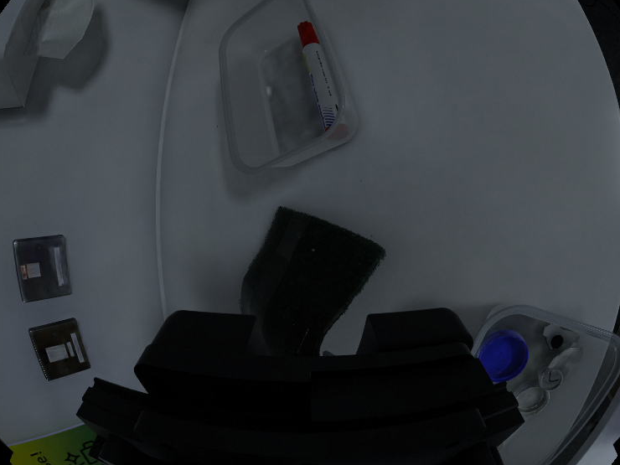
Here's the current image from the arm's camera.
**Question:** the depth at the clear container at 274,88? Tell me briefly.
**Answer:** The camera is 24.1 centimetres from the clear container at 274,88.

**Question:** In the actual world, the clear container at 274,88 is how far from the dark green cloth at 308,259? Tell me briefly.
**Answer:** Around 18.3 centimetres, point to point.

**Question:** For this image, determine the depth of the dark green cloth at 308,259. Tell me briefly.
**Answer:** Maybe 17.5 centimetres.

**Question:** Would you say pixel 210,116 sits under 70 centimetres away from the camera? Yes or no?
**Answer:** Yes.

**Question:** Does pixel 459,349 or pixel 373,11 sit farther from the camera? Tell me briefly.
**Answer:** It would be pixel 373,11.

